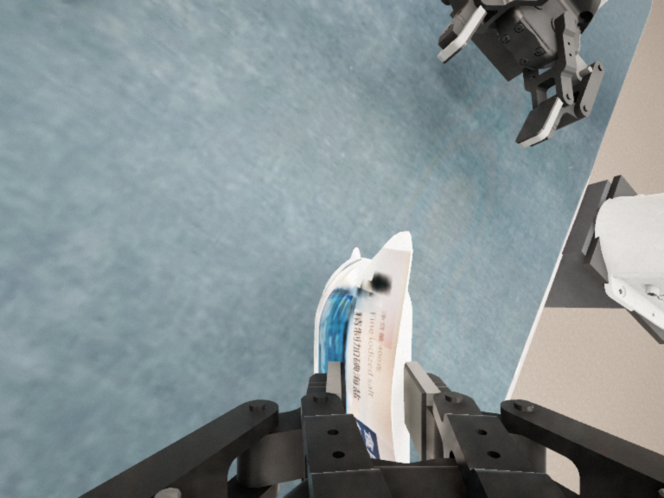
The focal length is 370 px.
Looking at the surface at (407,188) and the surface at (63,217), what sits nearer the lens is the surface at (63,217).
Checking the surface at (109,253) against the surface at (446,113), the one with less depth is the surface at (109,253).
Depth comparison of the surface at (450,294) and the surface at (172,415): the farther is the surface at (450,294).
